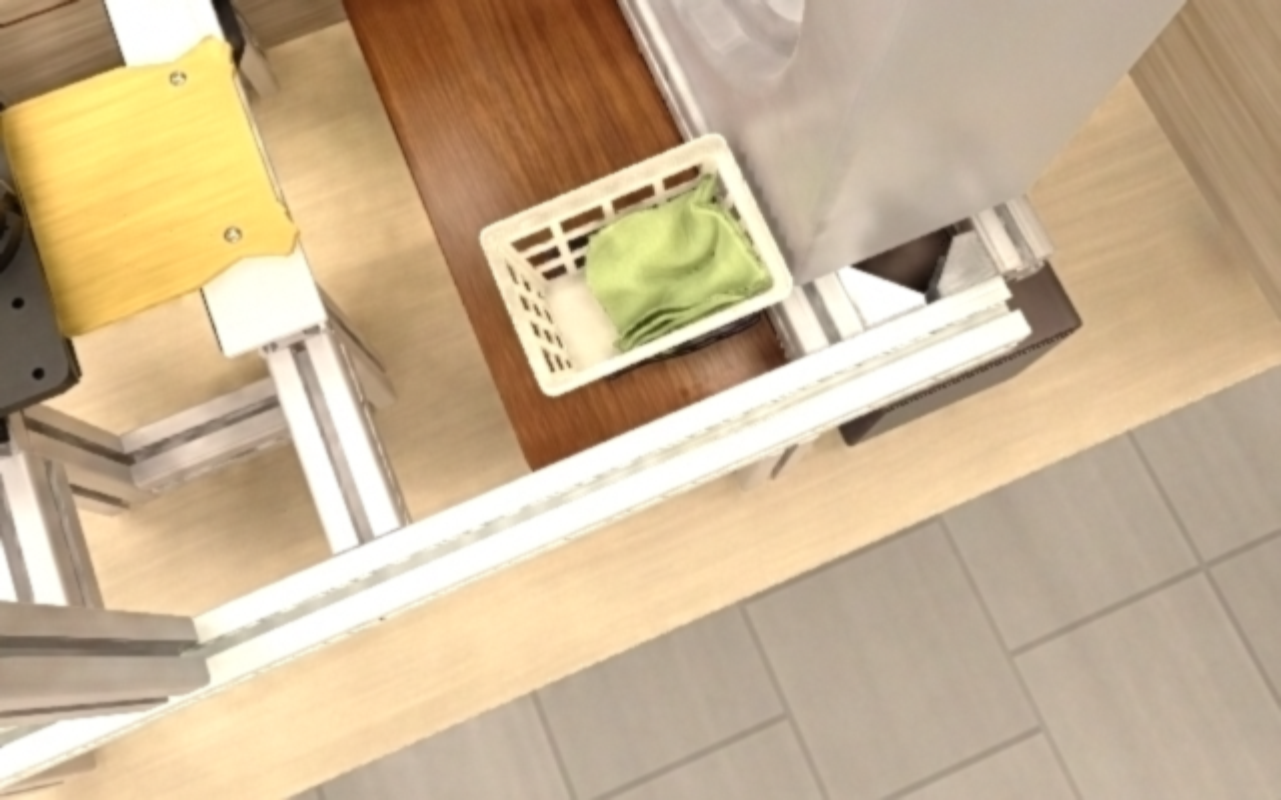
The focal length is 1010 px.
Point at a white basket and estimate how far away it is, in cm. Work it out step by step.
Pixel: (563, 297)
Endpoints: (510, 316), (760, 210)
Apparent size = sqrt((760 - 510)^2 + (316 - 210)^2) = 272 px
Real size: about 14.6 cm
Distance from the camera = focal length * real size / apparent size = 1010 * 14.6 / 272 = 54.2 cm
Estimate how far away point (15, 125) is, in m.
0.547
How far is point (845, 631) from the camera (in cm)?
138.1
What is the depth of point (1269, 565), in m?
1.400
